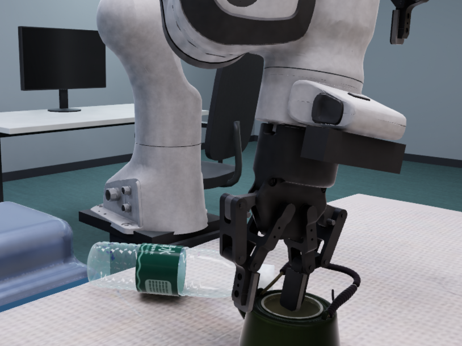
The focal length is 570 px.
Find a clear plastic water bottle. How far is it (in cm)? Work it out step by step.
Position in the image: (183, 266)
Endpoints: (159, 294), (163, 244)
Apparent size = √((163 − 159)² + (294 − 244)²) = 50 px
Actual size ≈ 6.0 cm
Depth = focal length × actual size ÷ apparent size = 570 × 6.0 ÷ 50 = 68.4 cm
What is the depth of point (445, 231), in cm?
98.3
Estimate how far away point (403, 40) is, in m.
0.66
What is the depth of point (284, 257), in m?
0.85
